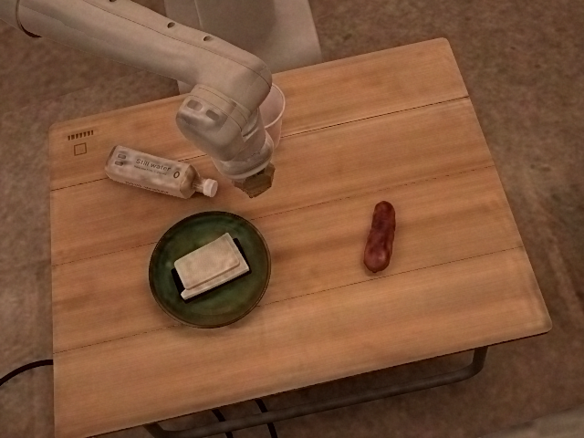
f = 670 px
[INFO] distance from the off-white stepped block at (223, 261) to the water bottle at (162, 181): 20.4 centimetres
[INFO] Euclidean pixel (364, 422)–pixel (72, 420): 65.0 centimetres
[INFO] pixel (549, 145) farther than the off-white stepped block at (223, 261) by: 60.6 centimetres
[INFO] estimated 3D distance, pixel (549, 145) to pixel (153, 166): 103.0 centimetres
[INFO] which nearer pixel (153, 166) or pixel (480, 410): pixel (153, 166)
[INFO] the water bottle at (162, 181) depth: 118.0 centimetres
